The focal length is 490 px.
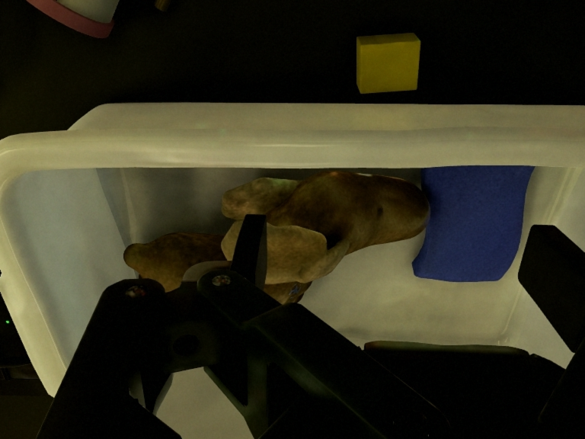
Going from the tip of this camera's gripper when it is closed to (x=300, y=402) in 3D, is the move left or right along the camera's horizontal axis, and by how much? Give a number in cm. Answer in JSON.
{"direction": "left", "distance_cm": 3.3}

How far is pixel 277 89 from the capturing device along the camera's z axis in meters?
0.292

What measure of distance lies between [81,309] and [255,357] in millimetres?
233

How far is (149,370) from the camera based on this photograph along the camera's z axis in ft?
0.375

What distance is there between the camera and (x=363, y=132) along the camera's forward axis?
20.9 cm

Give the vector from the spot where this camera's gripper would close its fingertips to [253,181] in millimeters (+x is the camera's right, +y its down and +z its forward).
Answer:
(-57, -25, 118)

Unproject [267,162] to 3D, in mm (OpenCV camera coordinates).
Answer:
(-10, -24, 207)

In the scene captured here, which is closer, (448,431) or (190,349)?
(448,431)

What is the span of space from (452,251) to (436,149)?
6.07 inches

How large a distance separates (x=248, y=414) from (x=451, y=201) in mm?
242

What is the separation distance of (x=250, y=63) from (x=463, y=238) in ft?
0.600

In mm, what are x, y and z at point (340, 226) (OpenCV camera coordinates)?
(27, 4, 277)

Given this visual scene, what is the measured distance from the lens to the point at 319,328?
0.303ft

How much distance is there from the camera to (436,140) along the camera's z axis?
205 millimetres

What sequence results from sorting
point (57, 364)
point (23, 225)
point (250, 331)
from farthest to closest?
1. point (57, 364)
2. point (23, 225)
3. point (250, 331)

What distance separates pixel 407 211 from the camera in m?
0.293

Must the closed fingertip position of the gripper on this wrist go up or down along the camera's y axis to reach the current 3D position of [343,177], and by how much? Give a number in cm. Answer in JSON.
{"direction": "up", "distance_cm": 2.7}

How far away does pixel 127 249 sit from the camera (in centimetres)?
29.5

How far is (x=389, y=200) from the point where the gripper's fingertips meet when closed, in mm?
118

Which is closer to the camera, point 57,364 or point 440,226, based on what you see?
point 57,364

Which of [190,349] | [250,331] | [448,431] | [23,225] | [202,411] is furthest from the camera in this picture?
[202,411]

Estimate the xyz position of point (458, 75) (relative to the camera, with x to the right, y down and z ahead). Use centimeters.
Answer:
(9.8, -8.5, 29.0)

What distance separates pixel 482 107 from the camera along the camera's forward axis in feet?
0.930

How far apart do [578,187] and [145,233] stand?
29.7 centimetres

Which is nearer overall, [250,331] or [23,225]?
[250,331]

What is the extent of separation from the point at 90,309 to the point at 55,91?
0.435 ft

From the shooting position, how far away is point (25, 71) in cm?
28.0
